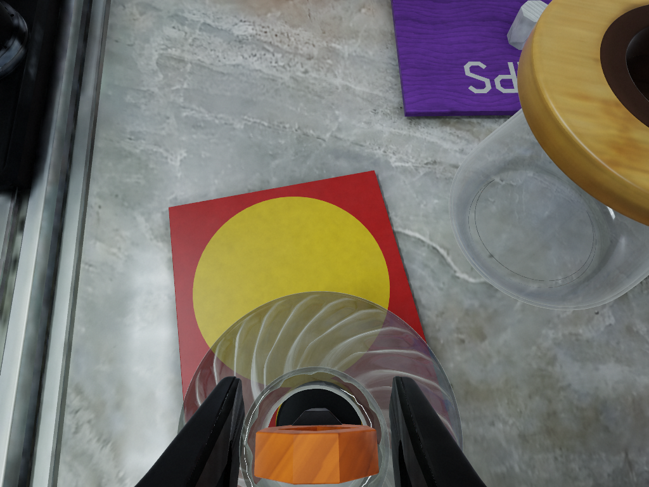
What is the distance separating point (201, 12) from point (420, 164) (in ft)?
0.662

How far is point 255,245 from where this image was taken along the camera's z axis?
22.5cm

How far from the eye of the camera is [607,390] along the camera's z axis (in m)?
0.203

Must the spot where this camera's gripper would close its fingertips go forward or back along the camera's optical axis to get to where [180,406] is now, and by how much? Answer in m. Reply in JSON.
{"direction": "forward", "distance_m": 0.099}

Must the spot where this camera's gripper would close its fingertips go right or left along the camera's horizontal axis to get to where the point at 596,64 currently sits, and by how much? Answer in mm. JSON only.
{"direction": "right", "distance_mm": 85}

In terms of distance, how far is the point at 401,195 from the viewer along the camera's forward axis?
0.798 feet

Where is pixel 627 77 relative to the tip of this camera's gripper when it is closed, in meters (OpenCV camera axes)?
(0.093, -0.088, 0.022)

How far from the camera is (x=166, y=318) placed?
0.214m

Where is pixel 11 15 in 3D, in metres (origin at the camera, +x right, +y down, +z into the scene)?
(-0.198, -0.144, 0.254)

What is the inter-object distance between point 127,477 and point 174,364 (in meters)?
0.053

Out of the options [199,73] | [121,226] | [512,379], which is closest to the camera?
[512,379]

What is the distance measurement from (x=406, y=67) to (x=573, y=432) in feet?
0.767

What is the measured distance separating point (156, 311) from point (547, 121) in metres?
0.197

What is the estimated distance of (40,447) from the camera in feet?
0.667

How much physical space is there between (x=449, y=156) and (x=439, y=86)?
5.0cm

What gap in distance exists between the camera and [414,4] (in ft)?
0.966

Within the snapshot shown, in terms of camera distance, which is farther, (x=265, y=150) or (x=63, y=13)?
(x=63, y=13)

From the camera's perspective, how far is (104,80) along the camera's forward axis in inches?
10.81

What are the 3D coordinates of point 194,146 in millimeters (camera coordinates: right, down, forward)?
(-83, -61, 255)

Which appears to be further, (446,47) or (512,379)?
(446,47)

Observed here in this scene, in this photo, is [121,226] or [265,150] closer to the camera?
[121,226]

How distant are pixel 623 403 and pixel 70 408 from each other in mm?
274

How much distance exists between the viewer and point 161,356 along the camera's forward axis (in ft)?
0.677

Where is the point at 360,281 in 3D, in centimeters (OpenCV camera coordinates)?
(1.9, 2.0, 21.7)

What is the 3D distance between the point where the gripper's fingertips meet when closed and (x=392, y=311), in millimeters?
119

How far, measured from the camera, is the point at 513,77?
26.9 centimetres

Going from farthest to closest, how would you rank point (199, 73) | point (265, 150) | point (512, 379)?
point (199, 73) → point (265, 150) → point (512, 379)
